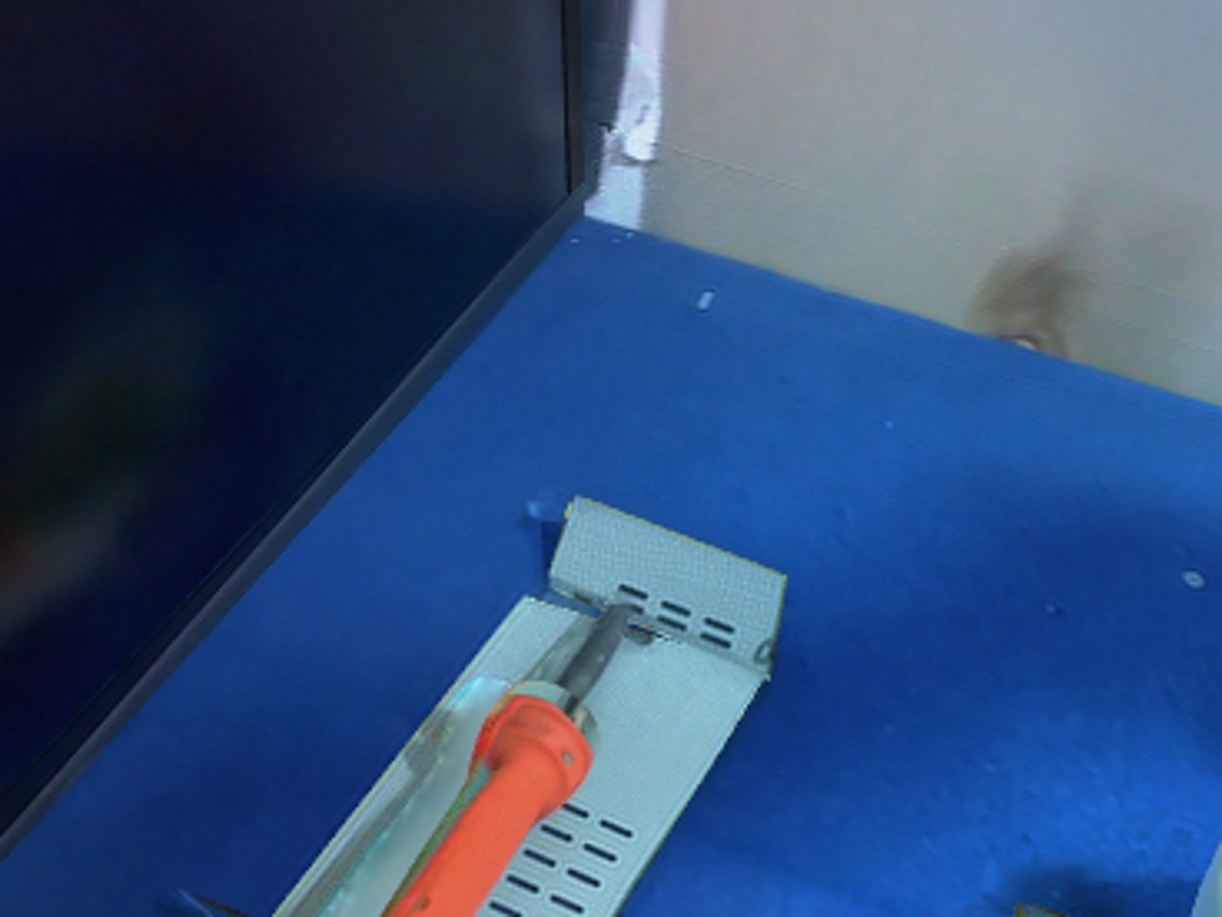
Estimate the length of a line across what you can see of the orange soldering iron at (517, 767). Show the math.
True span ~ 3.0 cm
Edges: (475, 744), (570, 796)
Span in the image = sqrt((570 - 475)**2 + (796 - 744)**2) = 108 px
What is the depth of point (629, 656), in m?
0.567
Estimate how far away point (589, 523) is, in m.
0.592
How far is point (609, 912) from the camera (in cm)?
49.2
